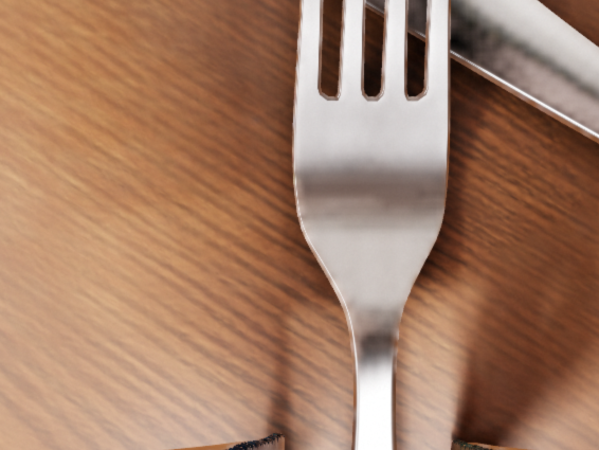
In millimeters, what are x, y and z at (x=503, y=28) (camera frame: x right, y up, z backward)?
(34, 33, -76)

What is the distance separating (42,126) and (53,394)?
0.05m

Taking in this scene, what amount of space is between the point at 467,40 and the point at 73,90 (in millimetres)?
70

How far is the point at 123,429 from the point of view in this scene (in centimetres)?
8.5

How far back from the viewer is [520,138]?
0.258ft

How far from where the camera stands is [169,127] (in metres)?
0.09

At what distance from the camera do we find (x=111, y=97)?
87 millimetres

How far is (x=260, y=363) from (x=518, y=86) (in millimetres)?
66

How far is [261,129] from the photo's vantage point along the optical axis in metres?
0.08

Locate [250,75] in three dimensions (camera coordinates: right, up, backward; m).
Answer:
(-0.008, 0.026, -0.084)

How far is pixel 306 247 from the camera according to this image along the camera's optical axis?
0.08 metres

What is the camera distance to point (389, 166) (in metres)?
0.08

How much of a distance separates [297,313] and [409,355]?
2.1 cm

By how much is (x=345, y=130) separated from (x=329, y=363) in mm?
41

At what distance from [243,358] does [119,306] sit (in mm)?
25

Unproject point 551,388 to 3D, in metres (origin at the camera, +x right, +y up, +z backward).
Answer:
(0.046, -0.029, -0.077)

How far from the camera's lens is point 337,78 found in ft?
0.27

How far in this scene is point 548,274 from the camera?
7.7cm
